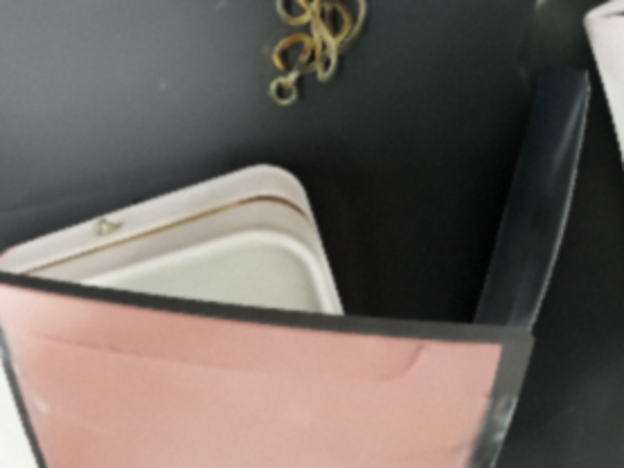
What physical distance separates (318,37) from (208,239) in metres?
0.057

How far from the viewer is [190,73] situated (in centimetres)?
12.2

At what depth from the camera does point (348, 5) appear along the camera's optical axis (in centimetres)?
11.9

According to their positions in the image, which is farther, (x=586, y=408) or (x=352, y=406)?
(x=586, y=408)

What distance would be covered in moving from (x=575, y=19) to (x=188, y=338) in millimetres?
130

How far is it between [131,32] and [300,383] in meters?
0.094

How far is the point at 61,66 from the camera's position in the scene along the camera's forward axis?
0.384 feet

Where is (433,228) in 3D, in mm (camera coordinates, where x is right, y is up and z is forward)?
(34, 1, 145)

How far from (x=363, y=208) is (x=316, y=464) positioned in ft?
0.256

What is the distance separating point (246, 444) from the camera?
0.074 metres

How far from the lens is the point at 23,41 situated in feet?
0.370

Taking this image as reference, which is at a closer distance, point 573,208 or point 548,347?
point 573,208

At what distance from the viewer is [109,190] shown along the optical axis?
0.131m

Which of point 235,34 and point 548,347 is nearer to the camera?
point 235,34

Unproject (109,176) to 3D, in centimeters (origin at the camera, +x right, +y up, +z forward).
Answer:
(-5.3, 1.5, 13.0)

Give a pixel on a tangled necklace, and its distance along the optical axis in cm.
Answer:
(327, 34), 11.5 cm

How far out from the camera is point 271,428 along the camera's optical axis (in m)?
0.073

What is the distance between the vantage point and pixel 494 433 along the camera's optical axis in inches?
3.11
